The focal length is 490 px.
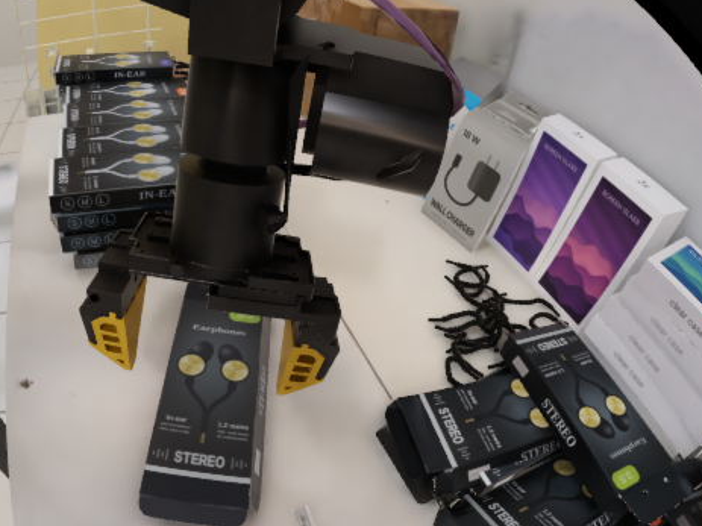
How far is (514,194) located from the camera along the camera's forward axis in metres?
0.557

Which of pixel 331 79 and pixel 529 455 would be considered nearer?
pixel 331 79

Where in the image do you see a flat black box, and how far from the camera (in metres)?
(492, 426), 0.362 metres

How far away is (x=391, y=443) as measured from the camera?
1.185 ft

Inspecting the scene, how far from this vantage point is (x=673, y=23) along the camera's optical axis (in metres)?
0.013

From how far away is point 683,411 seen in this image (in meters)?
0.357

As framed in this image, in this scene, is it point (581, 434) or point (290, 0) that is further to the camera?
point (581, 434)

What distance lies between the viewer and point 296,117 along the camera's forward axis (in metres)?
0.209

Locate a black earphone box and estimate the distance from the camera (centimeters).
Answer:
[217,460], 29.8 centimeters

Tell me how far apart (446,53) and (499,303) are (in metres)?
0.378

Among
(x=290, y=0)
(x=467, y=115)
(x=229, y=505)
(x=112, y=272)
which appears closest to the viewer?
(x=290, y=0)

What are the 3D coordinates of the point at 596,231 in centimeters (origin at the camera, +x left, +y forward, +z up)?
(-26.0, 46.9, 3.1)

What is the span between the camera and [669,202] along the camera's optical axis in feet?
1.368

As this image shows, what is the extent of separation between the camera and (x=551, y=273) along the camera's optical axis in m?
0.525

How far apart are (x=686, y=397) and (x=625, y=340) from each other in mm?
84

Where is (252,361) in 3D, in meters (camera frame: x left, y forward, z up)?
(0.076, 0.370, -0.078)

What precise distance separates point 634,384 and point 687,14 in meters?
0.494

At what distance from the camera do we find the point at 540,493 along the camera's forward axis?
33.4 cm

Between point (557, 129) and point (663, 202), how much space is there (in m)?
0.143
